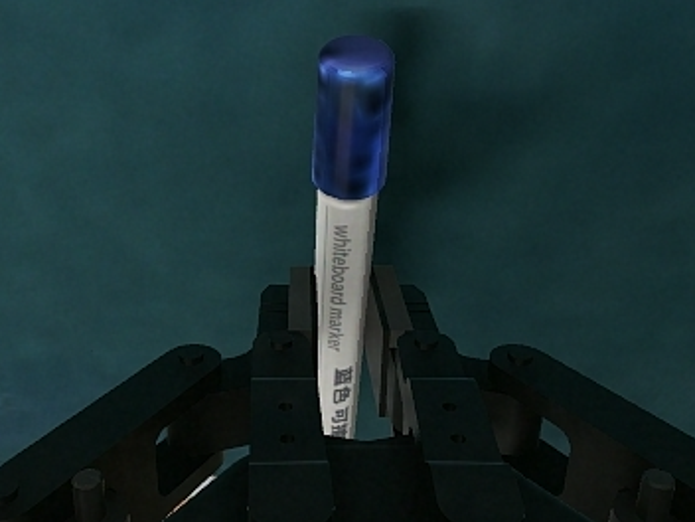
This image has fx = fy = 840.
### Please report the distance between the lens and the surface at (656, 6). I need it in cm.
19.3

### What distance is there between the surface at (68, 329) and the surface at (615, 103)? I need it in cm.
17.6

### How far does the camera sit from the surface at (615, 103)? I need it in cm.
21.1

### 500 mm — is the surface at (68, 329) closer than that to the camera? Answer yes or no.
Yes

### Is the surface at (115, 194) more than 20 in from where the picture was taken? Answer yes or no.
No

